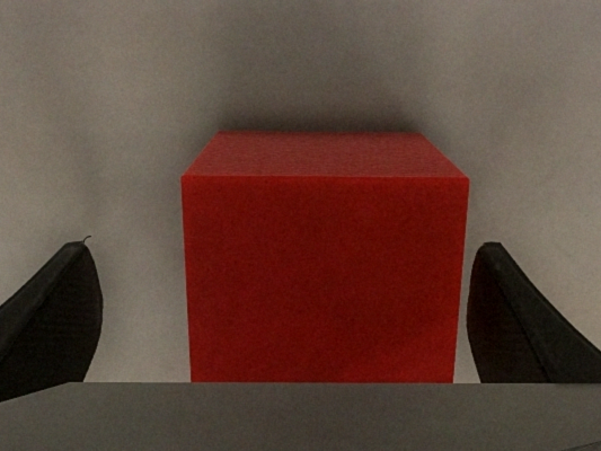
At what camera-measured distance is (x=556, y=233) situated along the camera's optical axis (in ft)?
0.552

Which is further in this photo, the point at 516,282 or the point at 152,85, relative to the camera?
the point at 152,85

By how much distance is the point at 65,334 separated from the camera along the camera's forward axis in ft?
0.448

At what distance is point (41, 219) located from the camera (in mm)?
168

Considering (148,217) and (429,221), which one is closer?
(429,221)

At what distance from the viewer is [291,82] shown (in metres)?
0.157

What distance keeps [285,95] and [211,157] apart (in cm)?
3.7

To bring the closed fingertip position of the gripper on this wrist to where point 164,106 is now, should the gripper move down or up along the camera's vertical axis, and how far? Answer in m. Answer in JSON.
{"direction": "up", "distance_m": 0.042}

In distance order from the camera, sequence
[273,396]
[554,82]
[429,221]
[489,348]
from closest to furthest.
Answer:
[273,396] → [429,221] → [489,348] → [554,82]

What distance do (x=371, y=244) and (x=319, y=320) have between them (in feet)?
0.057

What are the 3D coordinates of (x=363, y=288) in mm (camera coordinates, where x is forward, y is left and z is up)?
(119, -11, -11)

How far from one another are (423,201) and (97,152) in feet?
0.287

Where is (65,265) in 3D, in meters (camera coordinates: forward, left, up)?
(0.137, 0.048, -0.008)

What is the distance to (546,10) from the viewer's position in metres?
0.152

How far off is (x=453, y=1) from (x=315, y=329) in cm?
8.4

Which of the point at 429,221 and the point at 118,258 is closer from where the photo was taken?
the point at 429,221

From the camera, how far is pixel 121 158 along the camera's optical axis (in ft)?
0.535

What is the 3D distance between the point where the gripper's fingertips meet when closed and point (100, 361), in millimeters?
62

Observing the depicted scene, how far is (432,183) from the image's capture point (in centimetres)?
11.3

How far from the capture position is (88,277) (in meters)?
0.146

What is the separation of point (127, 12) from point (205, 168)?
57mm

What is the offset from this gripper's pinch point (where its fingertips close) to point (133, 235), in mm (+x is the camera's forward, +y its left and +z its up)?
(17, 39, 11)

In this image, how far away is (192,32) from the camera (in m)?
0.154

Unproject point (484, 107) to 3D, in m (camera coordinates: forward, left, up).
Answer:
(0.159, -0.045, 0.029)

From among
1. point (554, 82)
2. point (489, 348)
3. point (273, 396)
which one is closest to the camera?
point (273, 396)

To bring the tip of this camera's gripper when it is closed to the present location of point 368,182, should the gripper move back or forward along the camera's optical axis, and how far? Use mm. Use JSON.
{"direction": "back", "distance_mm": 39}

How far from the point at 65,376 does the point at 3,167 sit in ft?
0.191
